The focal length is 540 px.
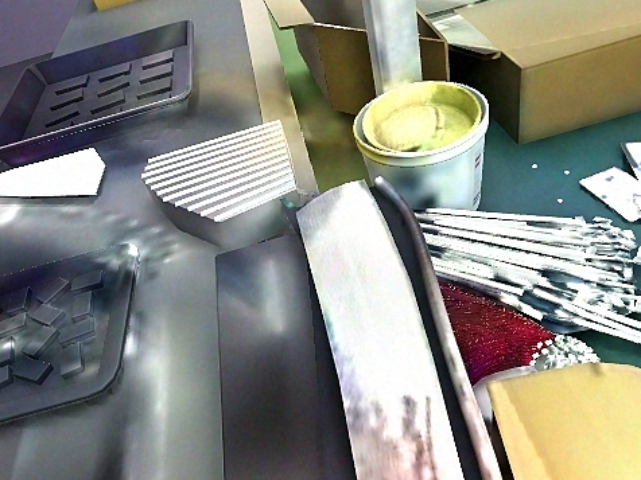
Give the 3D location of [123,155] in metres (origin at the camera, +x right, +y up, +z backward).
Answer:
(-0.293, 0.125, -0.813)

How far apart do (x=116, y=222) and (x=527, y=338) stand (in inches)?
19.93

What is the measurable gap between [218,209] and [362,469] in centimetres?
35.9

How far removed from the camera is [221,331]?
15.64 inches

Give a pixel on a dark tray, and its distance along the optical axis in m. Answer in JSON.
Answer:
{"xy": [85, 81], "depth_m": 1.033}

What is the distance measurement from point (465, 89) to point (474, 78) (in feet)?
0.603

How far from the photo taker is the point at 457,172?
50.2 cm

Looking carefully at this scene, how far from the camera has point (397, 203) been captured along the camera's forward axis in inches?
17.55

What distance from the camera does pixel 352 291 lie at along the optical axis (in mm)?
375

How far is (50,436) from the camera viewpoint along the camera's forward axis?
0.466 metres

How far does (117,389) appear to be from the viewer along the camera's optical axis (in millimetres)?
489

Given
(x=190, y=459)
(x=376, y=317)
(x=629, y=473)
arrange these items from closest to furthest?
(x=629, y=473), (x=376, y=317), (x=190, y=459)

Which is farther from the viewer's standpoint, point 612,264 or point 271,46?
point 271,46

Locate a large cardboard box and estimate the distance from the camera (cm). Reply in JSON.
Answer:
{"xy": [589, 45], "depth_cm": 57.4}

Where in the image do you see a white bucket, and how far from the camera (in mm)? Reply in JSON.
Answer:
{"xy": [447, 175], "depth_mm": 500}

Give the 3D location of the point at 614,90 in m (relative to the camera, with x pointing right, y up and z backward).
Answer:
(0.321, 0.162, -0.606)

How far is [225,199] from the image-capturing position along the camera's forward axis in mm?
590

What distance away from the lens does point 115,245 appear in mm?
630

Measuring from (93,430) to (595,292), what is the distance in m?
0.439

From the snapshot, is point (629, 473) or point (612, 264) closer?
point (629, 473)
